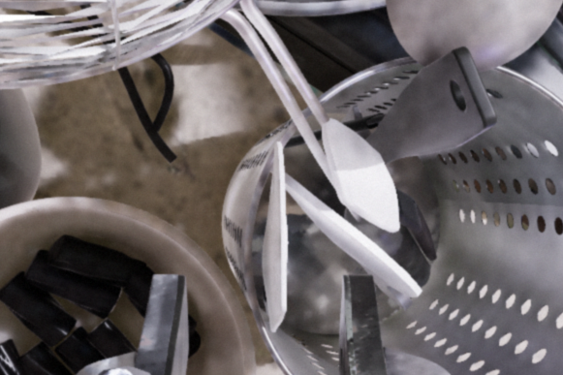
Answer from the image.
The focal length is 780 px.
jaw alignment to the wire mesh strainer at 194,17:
0.014 m to the left, 0.061 m up.
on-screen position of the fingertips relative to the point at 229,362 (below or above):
Above.
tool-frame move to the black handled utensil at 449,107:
0.044 m to the right, 0.038 m up, 0.027 m forward.
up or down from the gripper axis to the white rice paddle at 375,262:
Down.
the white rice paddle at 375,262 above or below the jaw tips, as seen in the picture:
Above.
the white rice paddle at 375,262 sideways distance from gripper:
0.036 m to the right.
